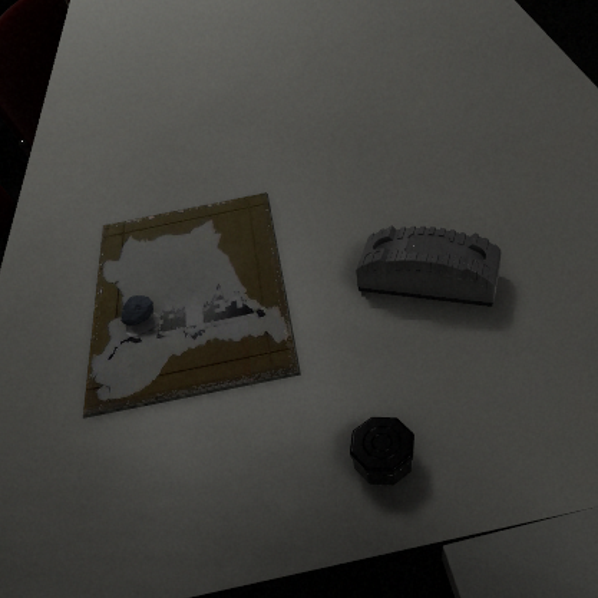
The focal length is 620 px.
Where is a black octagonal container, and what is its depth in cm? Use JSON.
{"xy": [375, 459], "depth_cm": 49.4}
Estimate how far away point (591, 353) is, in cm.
57.0
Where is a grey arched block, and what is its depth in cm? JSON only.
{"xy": [448, 277], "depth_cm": 60.3}
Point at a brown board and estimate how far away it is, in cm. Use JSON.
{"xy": [207, 304], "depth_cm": 66.2}
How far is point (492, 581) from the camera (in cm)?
45.1
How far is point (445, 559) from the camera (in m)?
0.475
